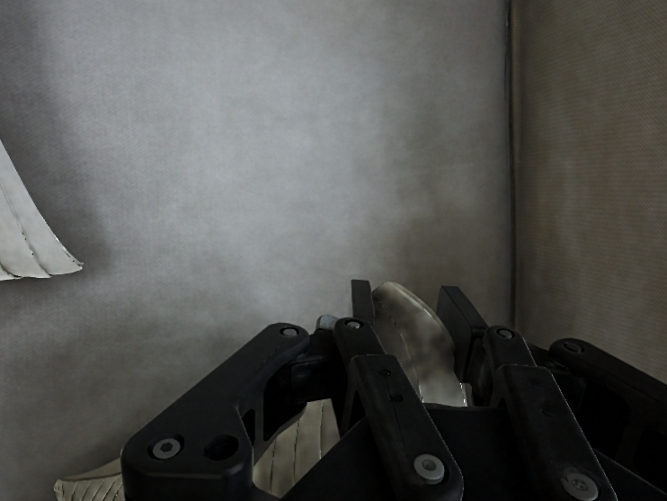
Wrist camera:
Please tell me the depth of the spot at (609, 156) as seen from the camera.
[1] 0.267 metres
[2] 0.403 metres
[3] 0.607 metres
[1] 0.267 metres

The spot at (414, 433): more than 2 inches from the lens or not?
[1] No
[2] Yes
[2] Yes

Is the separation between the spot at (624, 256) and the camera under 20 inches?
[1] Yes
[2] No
[1] Yes

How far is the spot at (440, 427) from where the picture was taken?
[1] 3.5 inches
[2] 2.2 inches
[1] 3.5 inches

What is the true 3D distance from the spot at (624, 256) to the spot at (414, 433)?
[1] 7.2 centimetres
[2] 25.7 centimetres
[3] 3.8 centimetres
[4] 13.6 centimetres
[2] 25.7 centimetres

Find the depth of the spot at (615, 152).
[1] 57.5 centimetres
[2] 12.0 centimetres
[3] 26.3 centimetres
[3] 26.3 centimetres

